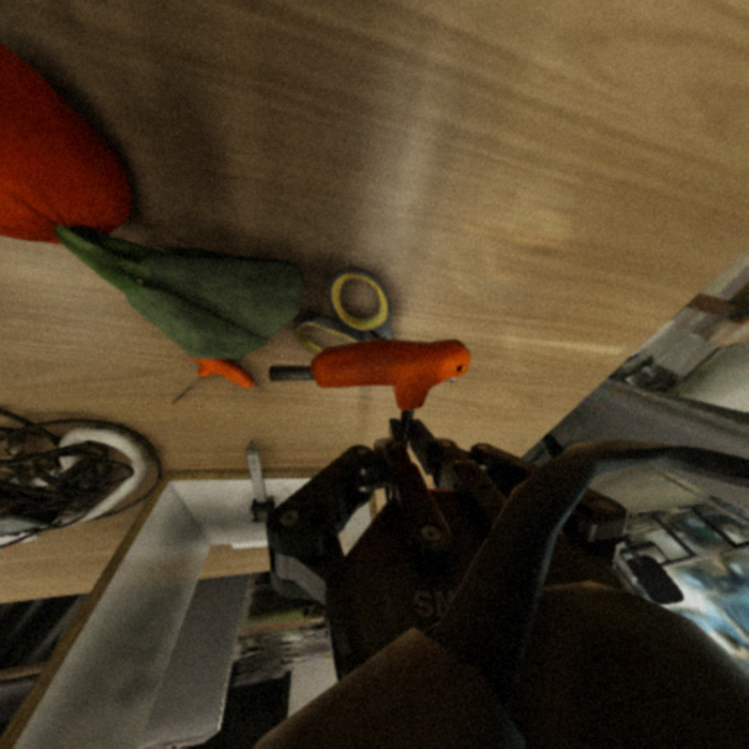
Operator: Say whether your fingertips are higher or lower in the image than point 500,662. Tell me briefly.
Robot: In the image, the fingertips appear higher than point 500,662.
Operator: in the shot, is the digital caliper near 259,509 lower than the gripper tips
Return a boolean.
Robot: True.
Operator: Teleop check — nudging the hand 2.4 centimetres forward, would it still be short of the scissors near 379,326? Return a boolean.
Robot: true
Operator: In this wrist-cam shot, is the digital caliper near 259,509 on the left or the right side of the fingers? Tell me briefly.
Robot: Left, that's it.
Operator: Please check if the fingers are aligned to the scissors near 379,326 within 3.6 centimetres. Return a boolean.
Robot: false
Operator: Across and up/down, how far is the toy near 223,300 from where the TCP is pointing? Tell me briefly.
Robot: That's 12.6 centimetres left and 9.5 centimetres up.
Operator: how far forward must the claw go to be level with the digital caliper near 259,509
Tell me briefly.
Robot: About 17.7 centimetres along the axis.
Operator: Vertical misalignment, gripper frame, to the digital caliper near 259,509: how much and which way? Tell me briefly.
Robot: It's 22.8 centimetres down.
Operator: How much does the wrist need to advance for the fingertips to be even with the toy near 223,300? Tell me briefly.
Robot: 1.3 centimetres more.
